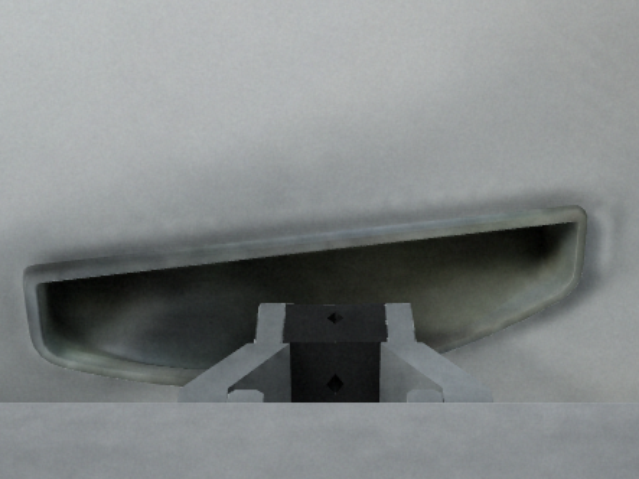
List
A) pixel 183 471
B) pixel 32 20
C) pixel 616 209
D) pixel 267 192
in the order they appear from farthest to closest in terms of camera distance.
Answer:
pixel 616 209 > pixel 267 192 > pixel 32 20 > pixel 183 471

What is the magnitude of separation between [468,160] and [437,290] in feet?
0.11

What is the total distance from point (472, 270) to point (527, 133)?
0.03 metres

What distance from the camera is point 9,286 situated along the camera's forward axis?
195 mm

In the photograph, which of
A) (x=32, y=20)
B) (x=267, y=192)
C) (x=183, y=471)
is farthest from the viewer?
(x=267, y=192)

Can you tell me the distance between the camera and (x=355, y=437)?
0.15 metres

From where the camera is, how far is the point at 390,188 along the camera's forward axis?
0.21 m

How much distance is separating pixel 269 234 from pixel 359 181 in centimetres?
2.0

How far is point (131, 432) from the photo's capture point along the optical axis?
5.92 inches

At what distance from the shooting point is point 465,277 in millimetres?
228

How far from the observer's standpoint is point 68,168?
19.0cm

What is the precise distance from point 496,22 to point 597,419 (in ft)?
0.27

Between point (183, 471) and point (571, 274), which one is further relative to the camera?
point (571, 274)

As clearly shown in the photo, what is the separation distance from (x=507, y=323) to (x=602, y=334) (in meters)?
0.03

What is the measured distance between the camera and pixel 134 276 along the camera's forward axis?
0.700ft

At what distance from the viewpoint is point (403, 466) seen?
0.14 meters

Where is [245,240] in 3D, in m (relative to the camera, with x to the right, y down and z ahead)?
(-0.014, 0.000, 0.203)

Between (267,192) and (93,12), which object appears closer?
(93,12)

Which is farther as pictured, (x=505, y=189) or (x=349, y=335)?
(x=505, y=189)

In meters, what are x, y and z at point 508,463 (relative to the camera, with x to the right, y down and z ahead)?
(0.025, 0.030, 0.144)

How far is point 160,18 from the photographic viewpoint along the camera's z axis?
18.3cm

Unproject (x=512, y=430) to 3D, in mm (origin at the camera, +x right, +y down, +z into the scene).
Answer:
(27, 27, 150)
